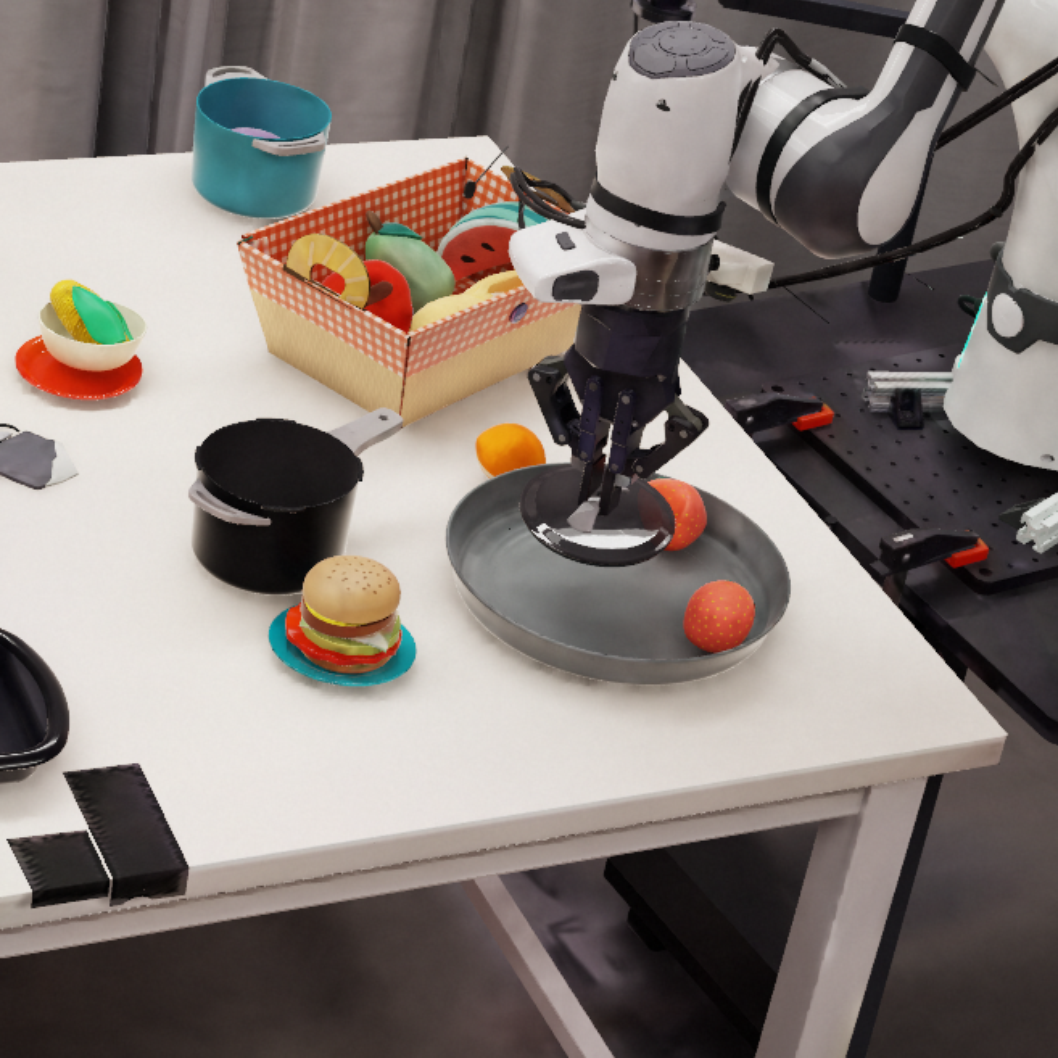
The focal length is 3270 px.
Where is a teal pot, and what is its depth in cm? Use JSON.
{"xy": [253, 187], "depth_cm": 271.3}
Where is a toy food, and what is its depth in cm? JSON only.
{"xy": [366, 593], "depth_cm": 218.3}
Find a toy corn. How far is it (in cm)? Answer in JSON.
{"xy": [108, 326], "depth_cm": 245.4}
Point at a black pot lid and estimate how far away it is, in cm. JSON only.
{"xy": [635, 533], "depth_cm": 227.4}
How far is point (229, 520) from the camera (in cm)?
221.5
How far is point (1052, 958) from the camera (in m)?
3.318
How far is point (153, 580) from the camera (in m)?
2.266
